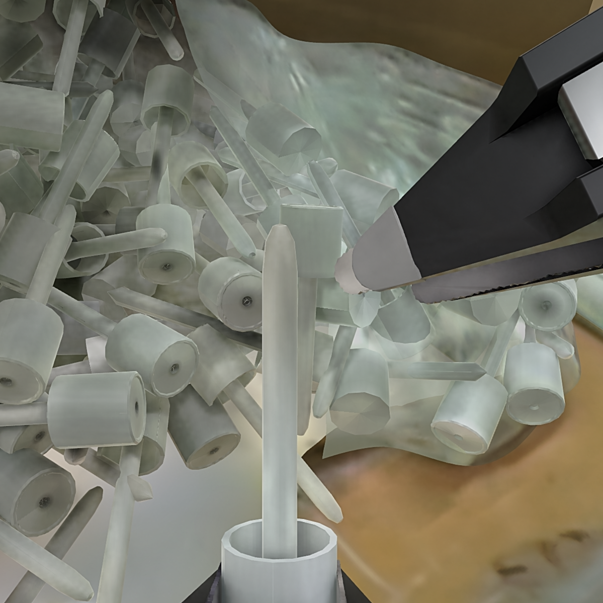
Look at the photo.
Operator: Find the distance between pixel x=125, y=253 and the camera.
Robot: The depth is 27.3 cm.
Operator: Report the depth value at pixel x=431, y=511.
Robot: Around 23.2 cm.
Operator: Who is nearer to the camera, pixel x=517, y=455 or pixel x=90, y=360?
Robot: Pixel x=90, y=360, I think.
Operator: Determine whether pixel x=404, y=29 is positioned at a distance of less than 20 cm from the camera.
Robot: No
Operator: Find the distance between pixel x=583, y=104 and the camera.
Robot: I'd estimate 7.2 cm.
